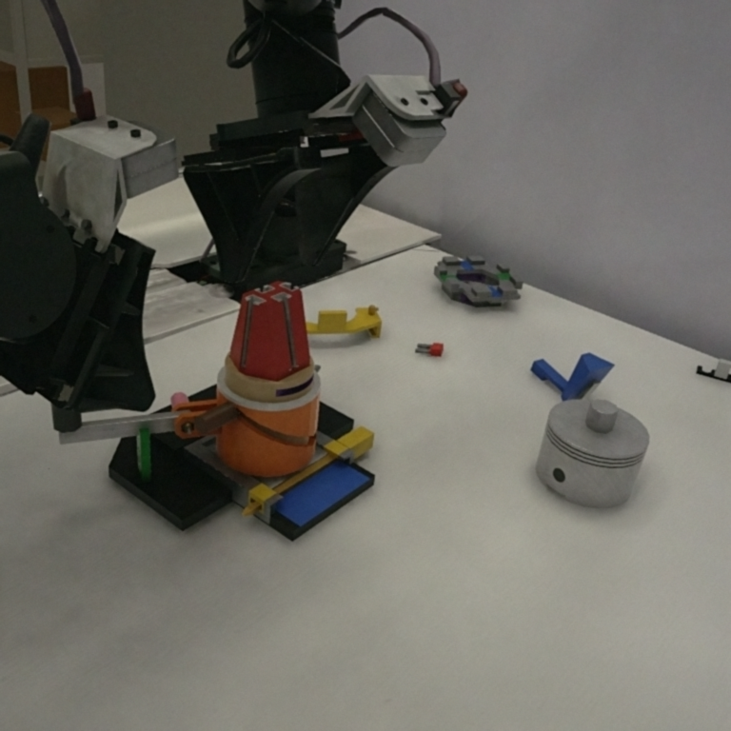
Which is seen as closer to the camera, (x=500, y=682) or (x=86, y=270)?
(x=86, y=270)

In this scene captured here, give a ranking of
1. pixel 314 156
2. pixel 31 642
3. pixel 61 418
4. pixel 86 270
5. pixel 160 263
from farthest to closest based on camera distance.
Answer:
pixel 160 263 > pixel 61 418 > pixel 31 642 > pixel 314 156 > pixel 86 270

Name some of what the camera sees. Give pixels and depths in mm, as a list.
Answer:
- piston [590, 442]: 672 mm
- blue wedge block [592, 371]: 794 mm
- beige hollow cylinder [279, 389]: 611 mm

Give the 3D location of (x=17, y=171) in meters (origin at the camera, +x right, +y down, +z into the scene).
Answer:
(-0.136, -0.076, 0.319)

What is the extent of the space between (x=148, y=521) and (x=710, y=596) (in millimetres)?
426

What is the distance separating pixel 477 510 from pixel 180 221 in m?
0.678

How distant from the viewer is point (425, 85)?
47.8 cm

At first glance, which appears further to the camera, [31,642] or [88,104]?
[31,642]

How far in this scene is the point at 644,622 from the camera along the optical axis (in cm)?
57.9

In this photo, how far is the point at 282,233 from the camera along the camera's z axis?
98.6 cm

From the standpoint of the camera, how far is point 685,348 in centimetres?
97.3

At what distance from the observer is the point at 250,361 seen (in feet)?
1.990

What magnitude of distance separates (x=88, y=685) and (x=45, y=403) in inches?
12.62

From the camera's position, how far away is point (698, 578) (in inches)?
24.59

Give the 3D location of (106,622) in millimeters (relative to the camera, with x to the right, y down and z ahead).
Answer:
(-169, 167, 529)

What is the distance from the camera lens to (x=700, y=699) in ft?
1.722

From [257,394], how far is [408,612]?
19.2 centimetres

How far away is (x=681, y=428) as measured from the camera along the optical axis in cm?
81.3
